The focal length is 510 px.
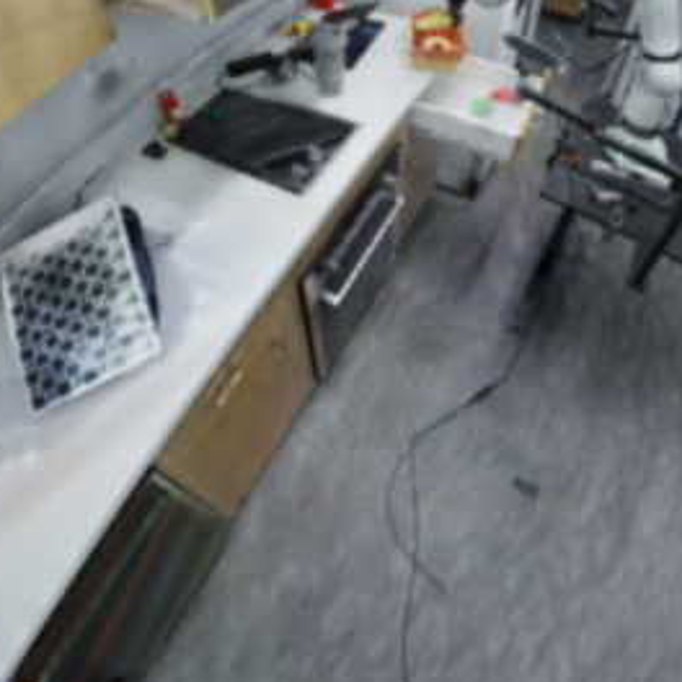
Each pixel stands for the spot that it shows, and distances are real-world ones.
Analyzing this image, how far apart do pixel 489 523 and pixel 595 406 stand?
0.617m

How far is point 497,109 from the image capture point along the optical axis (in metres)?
1.564

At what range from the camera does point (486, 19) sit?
1.527 m

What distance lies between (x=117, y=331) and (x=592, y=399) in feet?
5.478

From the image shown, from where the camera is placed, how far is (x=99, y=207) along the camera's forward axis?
3.384 feet

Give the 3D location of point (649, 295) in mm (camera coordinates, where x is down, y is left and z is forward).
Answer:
(-155, -1393, 2024)

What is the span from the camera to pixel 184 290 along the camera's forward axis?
1.053m

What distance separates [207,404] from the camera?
1.050m

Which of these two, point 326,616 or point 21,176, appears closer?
point 21,176

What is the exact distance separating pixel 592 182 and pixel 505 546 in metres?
1.217

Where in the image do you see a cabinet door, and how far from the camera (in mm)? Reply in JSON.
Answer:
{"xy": [251, 430], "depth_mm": 1395}

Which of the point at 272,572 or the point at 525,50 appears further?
the point at 272,572

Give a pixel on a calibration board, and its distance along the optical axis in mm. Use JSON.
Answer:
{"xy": [63, 350], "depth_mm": 946}

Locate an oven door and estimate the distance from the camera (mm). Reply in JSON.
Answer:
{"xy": [357, 288], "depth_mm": 1659}

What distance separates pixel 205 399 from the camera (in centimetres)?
105.1

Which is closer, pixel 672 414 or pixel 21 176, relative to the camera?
pixel 21 176

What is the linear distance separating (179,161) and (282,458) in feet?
3.436

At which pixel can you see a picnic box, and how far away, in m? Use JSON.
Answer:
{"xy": [455, 55], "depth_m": 1.347}

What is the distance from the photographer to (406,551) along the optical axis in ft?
5.267

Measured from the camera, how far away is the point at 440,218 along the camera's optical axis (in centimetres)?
227.1

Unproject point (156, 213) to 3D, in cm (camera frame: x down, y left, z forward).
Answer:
(-29.6, 45.3, 116.2)
